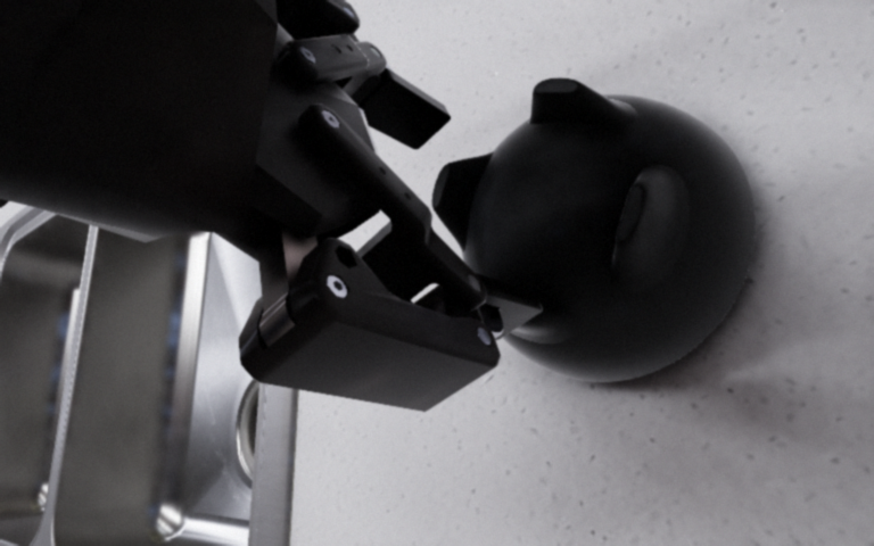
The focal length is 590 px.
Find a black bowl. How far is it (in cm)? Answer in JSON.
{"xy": [610, 242], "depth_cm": 19.9}
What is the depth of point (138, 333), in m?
0.70
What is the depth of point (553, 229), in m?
0.21
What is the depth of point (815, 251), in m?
0.20
